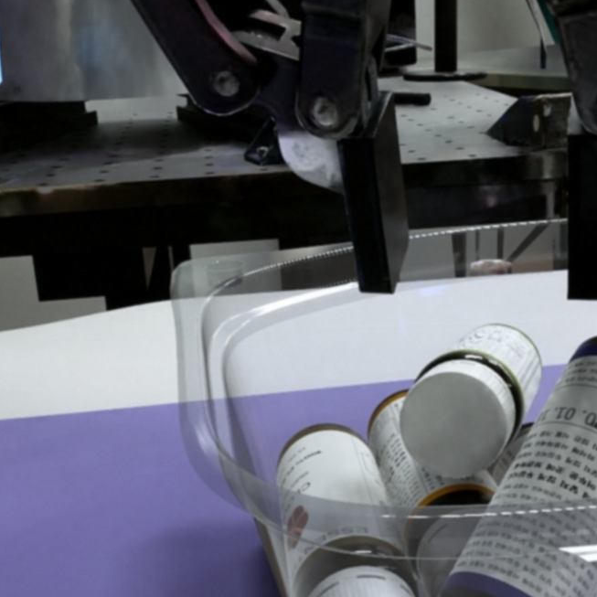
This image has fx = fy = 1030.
<question>What depth would a depth sensor at the camera report for the spot at pixel (151, 17)? In meters, please. Just the number.</question>
<answer>0.186</answer>
<question>what is distance between the spot at pixel (151, 17) and the spot at pixel (541, 70)
In meters, please. Just the number.</question>
<answer>1.755</answer>
<question>how far apart the spot at pixel (91, 526) and the spot at pixel (171, 23)
In meters, please. Just the number.</question>
<answer>0.131</answer>
<question>How far back from the lens is the spot at pixel (91, 526)? In meters, please. Just the number.</question>
<answer>0.258</answer>
<question>Who's farther from the camera here, the spot at pixel (287, 62) or the spot at pixel (248, 158)?</question>
<answer>spot at pixel (248, 158)</answer>
<question>Camera-to-spot at pixel (541, 70) range? In meters, please. Just the number.</question>
<answer>1.839</answer>
